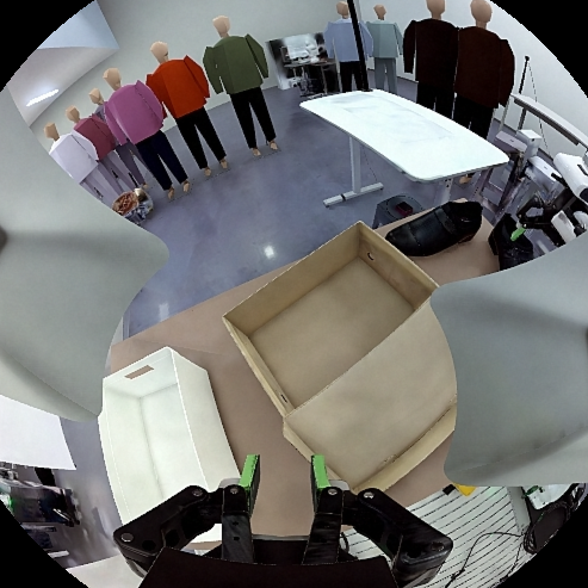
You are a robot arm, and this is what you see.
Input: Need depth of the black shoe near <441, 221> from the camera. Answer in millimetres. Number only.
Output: 472
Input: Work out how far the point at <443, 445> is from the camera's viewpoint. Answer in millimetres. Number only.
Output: 333
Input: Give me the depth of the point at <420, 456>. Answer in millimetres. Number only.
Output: 312
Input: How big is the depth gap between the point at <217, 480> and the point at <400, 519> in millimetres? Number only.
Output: 231
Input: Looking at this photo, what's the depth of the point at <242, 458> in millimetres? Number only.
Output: 396
